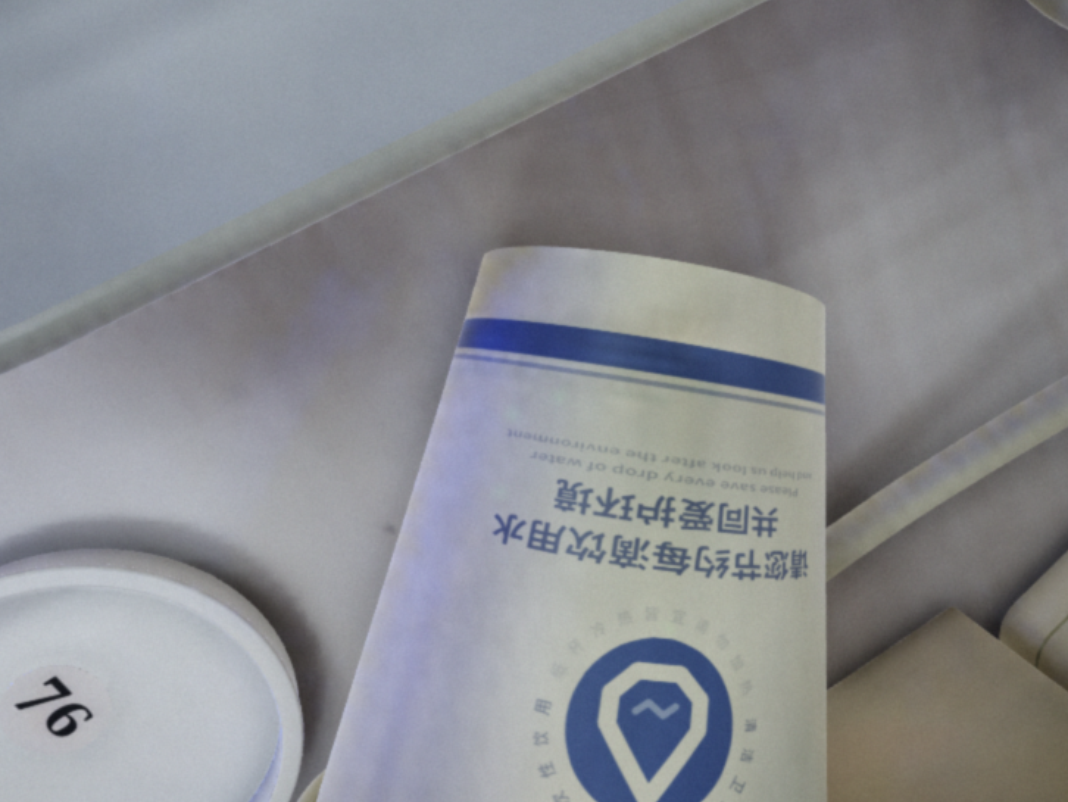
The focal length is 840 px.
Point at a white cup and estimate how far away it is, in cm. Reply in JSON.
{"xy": [633, 773], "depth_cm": 8.9}
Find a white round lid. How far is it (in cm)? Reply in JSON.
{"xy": [80, 767], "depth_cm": 14.2}
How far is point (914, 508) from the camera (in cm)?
15.4
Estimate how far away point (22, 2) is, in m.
0.07
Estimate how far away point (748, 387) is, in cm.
10.0
